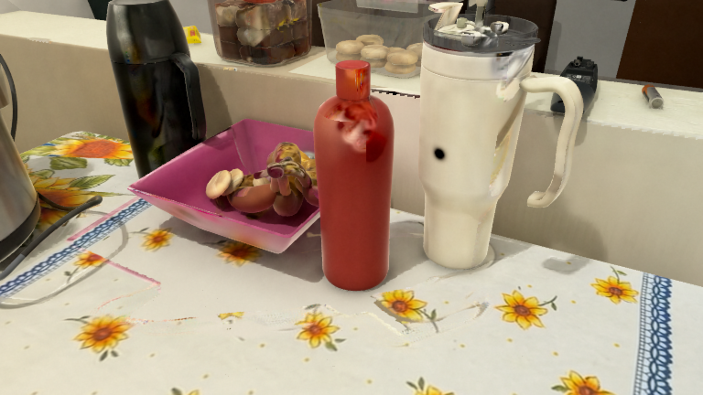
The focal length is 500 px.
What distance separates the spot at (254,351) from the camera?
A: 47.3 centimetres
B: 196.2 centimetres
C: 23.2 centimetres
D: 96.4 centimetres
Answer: A
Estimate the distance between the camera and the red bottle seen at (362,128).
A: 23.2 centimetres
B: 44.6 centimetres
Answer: B
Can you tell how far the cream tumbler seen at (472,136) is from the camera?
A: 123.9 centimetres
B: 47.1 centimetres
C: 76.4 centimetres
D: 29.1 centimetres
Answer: B
